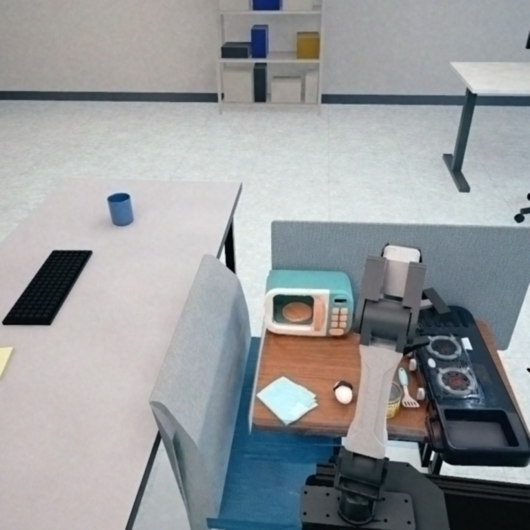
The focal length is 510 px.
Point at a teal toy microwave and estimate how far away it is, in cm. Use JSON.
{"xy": [290, 305], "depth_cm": 130.0}
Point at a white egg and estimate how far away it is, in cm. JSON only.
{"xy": [344, 395], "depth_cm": 113.2}
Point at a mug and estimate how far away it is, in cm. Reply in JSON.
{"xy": [125, 214], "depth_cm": 177.7}
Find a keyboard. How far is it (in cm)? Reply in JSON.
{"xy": [47, 301], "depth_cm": 141.1}
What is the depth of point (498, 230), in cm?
124.7
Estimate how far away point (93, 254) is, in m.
1.647
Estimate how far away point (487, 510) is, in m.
0.976
